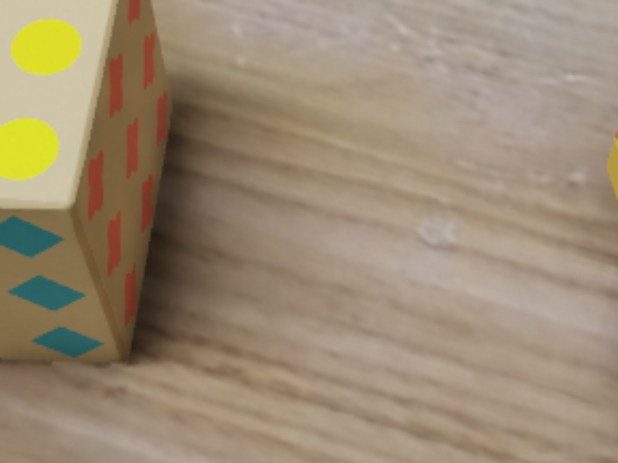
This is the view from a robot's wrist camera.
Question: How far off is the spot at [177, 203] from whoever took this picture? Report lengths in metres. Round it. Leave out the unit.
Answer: 0.26

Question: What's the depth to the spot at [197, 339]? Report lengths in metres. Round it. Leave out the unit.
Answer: 0.25

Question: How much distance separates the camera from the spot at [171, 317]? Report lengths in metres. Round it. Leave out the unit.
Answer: 0.25

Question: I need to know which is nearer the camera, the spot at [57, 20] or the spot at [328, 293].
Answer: spot at [57, 20]

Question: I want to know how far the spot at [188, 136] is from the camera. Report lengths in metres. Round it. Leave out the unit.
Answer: 0.27

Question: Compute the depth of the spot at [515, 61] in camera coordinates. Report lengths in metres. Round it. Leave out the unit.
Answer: 0.28

